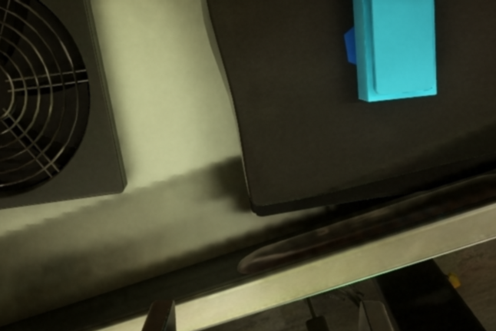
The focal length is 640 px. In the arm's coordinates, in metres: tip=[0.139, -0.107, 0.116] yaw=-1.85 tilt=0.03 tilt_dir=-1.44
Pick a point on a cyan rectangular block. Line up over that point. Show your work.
Cyan rectangular block: pixel (405, 37)
Going straight down, the gripper lands at: (259, 201)
Offset right in the picture ≈ 0.063 m
Offset up in the picture ≈ 0.085 m
Picture right, in the arm's axes = (cos(yaw), sin(yaw)) = (cos(-1.85), sin(-1.85)) = (-0.276, -0.961)
Picture up, in the arm's axes = (-sin(yaw), cos(yaw)) = (0.961, -0.276)
Move = offset right · picture right + offset up · picture up = 0.063 · (-0.276, -0.961) + 0.085 · (0.961, -0.276) = (0.064, -0.084) m
Goal = tip + move = (0.139, -0.107) + (0.064, -0.084) = (0.203, -0.191) m
Distance to move = √(0.064² + (-0.084)²) = 0.106 m
Lined up before the move (within 0.02 m)? 0.106 ≥ 0.02, so no
